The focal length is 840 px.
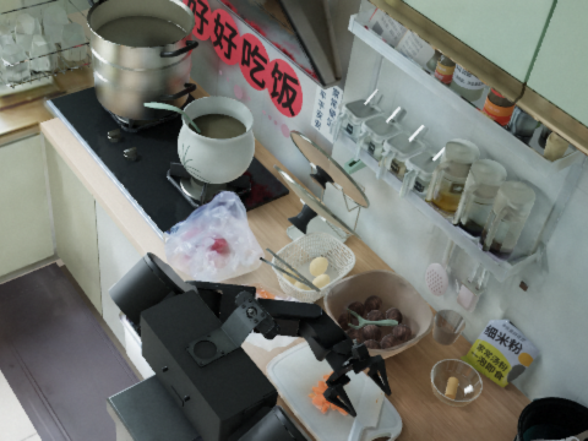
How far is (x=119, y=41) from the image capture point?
2.508 m

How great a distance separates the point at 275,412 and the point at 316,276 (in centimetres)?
94.3

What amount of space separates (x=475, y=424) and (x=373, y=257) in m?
0.560

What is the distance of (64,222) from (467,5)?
1950 mm

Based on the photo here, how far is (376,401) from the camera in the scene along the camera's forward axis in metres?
1.976

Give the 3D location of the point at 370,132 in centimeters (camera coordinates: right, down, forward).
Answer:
(18.3, -21.0, 201.3)

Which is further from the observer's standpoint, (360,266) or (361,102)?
(360,266)

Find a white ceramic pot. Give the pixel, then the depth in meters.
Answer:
(212,159), 2.291 meters

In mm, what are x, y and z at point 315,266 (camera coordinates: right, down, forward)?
(57, 123, 2239)

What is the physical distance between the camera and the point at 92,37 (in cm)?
243.2

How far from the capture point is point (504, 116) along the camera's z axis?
5.494ft

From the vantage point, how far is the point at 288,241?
2.356 metres

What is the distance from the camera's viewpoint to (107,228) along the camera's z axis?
8.256 ft

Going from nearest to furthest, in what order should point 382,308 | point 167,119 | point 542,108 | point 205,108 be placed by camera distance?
1. point 542,108
2. point 382,308
3. point 205,108
4. point 167,119

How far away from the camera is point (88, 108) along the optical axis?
266.2 cm

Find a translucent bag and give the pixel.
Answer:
[214,249]

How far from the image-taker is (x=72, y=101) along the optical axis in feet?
8.791

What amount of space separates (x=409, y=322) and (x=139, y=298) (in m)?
0.895

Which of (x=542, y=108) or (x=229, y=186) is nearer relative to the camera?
(x=542, y=108)
